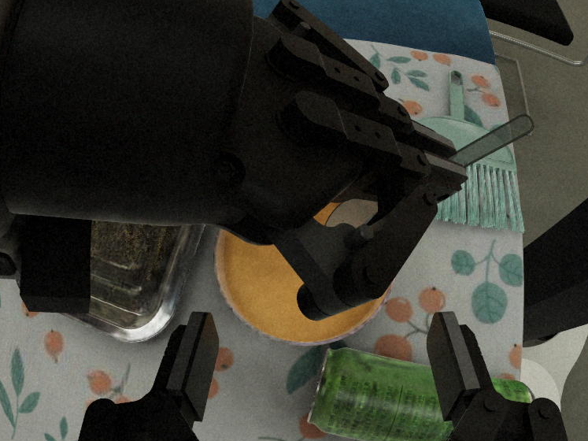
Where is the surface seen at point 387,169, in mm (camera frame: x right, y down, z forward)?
(32, -17, 119)

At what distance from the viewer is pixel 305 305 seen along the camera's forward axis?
0.098m

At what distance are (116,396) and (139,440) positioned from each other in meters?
0.184

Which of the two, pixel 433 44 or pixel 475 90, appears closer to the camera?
pixel 475 90

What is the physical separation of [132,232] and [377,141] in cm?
25.3

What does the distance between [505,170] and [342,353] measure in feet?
0.755

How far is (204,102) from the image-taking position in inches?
2.50

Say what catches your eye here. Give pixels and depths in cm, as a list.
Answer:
- grey spoon (519, 127): 13.8 cm
- mint green brush (486, 199): 28.9 cm

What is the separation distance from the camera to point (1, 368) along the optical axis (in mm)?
246

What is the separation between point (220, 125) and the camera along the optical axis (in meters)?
0.068

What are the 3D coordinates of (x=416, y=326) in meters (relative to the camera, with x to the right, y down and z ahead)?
(0.091, 0.080, 0.251)

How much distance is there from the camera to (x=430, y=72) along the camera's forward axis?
1.186 ft

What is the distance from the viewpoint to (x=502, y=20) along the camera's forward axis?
0.859 meters

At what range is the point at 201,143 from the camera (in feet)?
0.221

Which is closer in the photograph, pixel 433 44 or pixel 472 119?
pixel 472 119

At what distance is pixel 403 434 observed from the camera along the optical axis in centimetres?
17.5

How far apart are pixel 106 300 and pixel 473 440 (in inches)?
11.08
